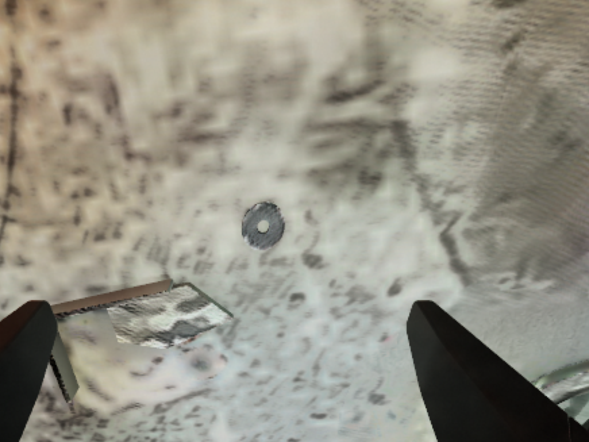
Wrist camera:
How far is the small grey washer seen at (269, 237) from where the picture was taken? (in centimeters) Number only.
18.7
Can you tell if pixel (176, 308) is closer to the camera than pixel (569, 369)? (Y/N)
Y
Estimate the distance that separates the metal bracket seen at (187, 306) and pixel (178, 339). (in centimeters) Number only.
2.1
